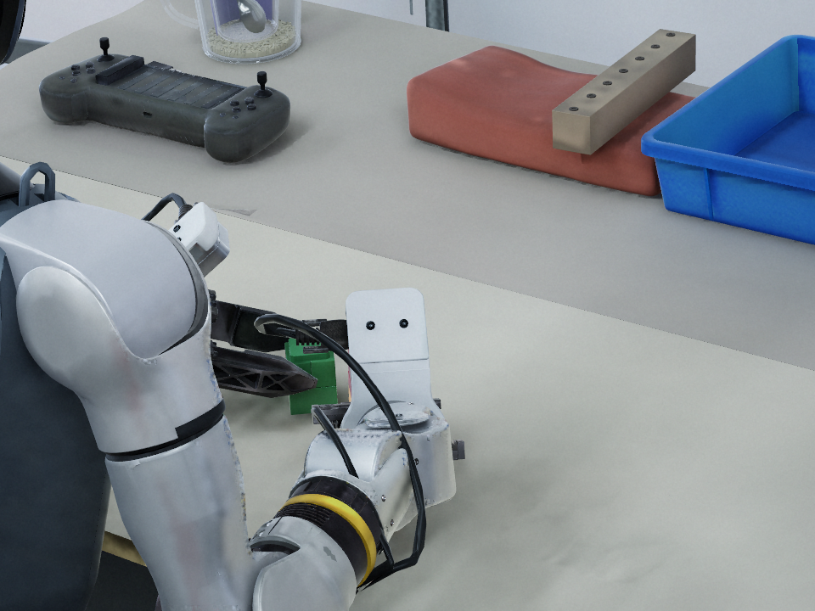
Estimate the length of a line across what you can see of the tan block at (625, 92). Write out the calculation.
True size ≈ 4.4 cm
Endpoints: (606, 68), (641, 113)
Size in pixels = √((641 - 606)² + (113 - 68)²) = 57 px
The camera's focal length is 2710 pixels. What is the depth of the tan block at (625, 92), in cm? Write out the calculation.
Distance = focal length · true size / size in pixels = 2710 · 4.4 / 57 = 209.2 cm
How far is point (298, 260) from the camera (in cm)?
201.1
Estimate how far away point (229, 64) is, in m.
2.362
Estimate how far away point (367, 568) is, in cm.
147.4
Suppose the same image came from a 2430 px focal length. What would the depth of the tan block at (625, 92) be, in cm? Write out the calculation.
Distance = focal length · true size / size in pixels = 2430 · 4.4 / 57 = 187.6 cm
